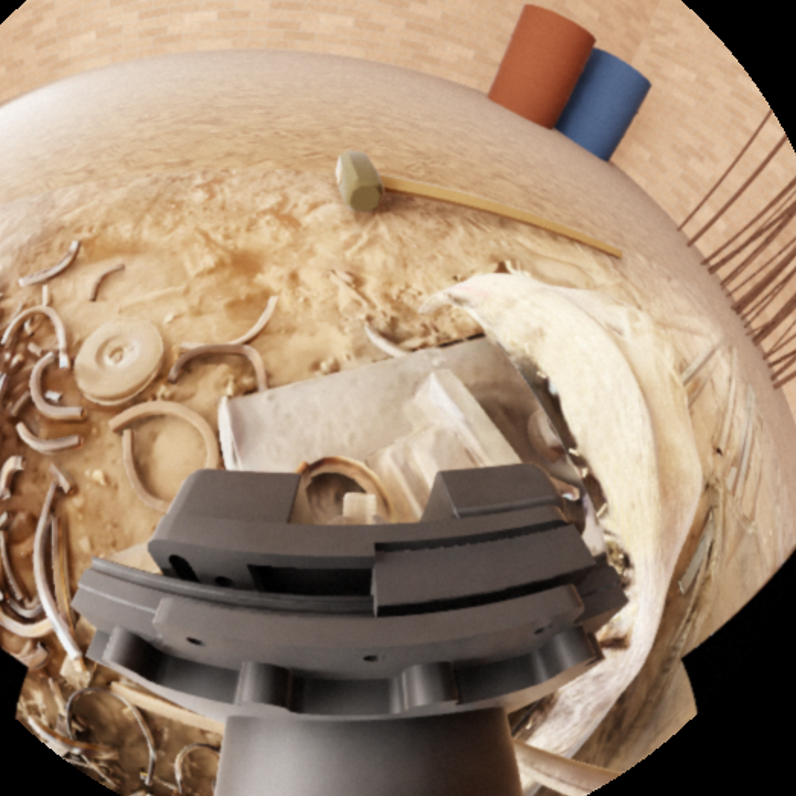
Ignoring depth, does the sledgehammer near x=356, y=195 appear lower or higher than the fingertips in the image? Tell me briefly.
The sledgehammer near x=356, y=195 is higher in the image.

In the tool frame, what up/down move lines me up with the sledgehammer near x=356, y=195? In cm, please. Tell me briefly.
The gripper should go 17.2 centimeters up.

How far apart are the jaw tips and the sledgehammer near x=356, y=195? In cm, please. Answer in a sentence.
The sledgehammer is located 40.6 centimeters from the end effector's fingertips.

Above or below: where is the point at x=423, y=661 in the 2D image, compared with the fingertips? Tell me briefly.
The point at x=423, y=661 appears below the fingertips in the 2D image.

